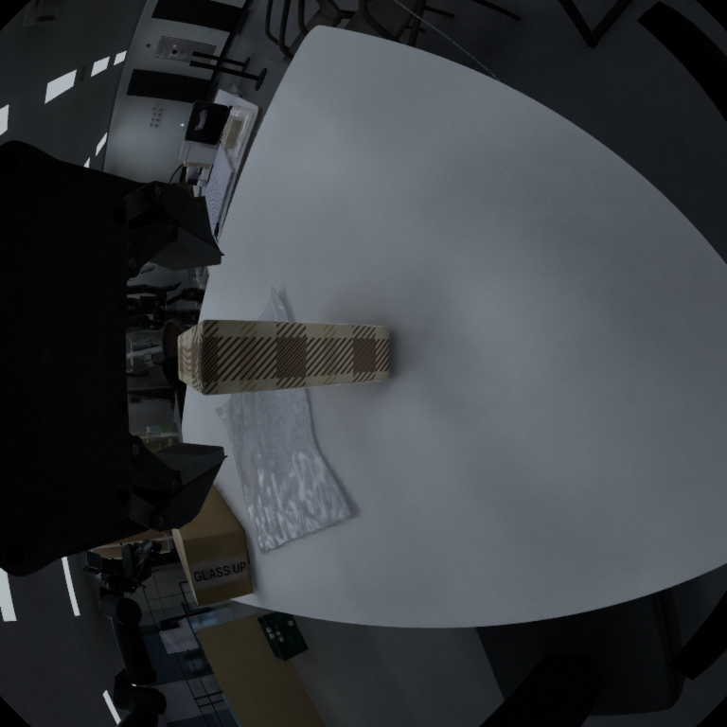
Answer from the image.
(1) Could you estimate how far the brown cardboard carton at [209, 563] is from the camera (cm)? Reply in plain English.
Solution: Along the camera's viewing axis, the brown cardboard carton at [209, 563] is 42.4 centimetres out.
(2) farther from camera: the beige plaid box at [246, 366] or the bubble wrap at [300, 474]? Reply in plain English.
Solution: Of the beige plaid box at [246, 366] and the bubble wrap at [300, 474], the one sitting further away is the bubble wrap.
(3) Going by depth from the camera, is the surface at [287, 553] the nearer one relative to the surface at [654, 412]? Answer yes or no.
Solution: No.
